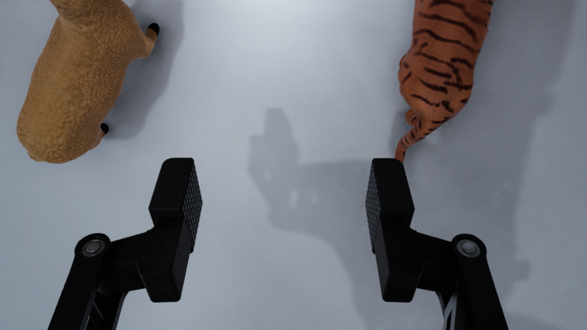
viewer distance to the orange tiger toy @ column 428, row 93 (inches):
5.5
camera range to the tan animal toy @ column 66, row 86 (inches):
5.9
the spot at pixel column 150, row 121 to the orange tiger toy @ column 428, row 93 dist (inches):
5.0
